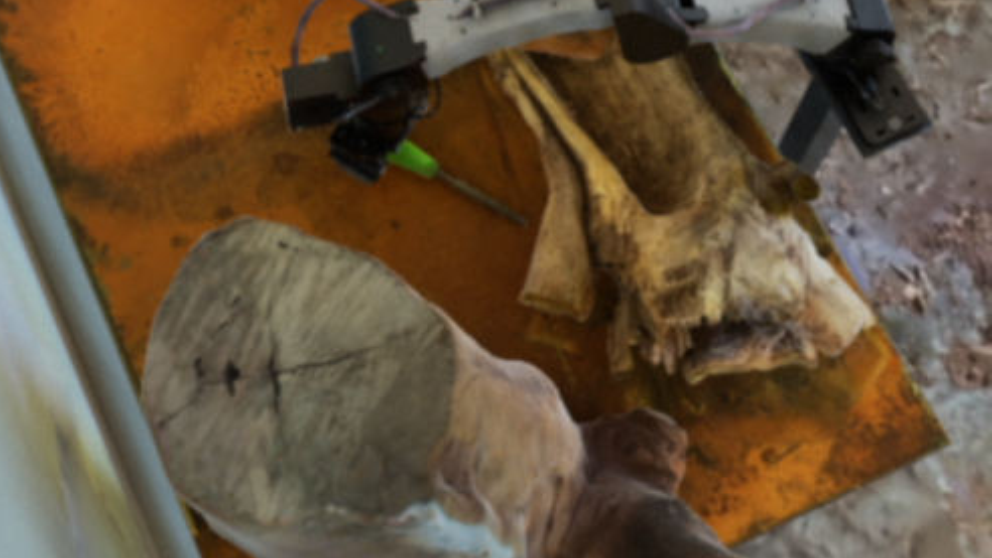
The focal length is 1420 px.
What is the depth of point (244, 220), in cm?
124.6
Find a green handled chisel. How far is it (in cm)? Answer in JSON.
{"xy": [422, 164], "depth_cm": 156.5}
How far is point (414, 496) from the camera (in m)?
1.079
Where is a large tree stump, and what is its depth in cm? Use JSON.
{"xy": [287, 351], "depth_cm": 117.6}
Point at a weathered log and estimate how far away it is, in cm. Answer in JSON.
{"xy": [658, 166], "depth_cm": 152.6}
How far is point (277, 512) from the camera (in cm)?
111.6
